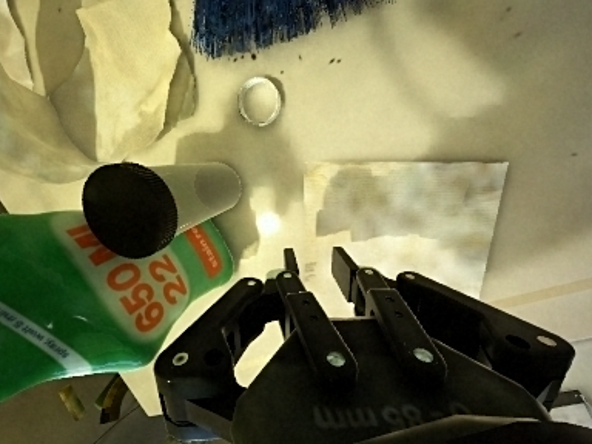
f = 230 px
The range offset of the crumpled paper towel located at (125, 90) beyond the small bottle located at (221, 193) is 0.031 m.
From the look of it, the white bottle cap located at (258, 107) is 0.188 m from the camera.
From the lens, the spot at (125, 339) is about 0.117 m away.
In this photo, of the spot at (193, 241) and the spot at (366, 404), the more distant one is the spot at (193, 241).
Measured from the camera, the spot at (418, 258) is 0.199 m away.
The distance of the crumpled paper towel located at (125, 90) from the small bottle located at (221, 193) is about 0.146 m.
